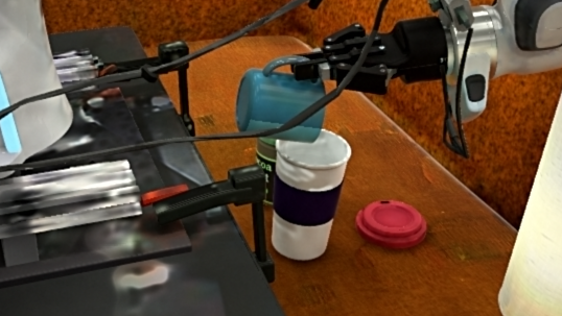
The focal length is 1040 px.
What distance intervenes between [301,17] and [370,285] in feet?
2.640

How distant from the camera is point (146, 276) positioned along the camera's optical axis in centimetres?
80.3

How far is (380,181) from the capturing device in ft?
4.958

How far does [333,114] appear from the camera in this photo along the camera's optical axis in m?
1.688

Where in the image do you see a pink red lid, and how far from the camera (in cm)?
[387, 216], 139.2 cm

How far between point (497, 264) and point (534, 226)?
0.386m

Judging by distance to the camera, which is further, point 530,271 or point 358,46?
point 358,46

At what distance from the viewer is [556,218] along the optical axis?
0.942 metres

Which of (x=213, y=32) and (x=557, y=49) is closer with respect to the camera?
(x=557, y=49)

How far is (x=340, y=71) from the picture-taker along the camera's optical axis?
1.155 m

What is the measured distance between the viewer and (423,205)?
1456mm

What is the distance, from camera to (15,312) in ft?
2.511

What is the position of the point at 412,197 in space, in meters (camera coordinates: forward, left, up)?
(1.476, -0.187, -0.056)

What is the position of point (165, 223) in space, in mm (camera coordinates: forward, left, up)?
(835, 93, -53)

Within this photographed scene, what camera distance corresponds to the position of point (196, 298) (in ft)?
2.560

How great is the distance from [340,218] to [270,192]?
102 millimetres

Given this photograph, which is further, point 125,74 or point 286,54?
point 286,54

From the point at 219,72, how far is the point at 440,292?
0.666 meters
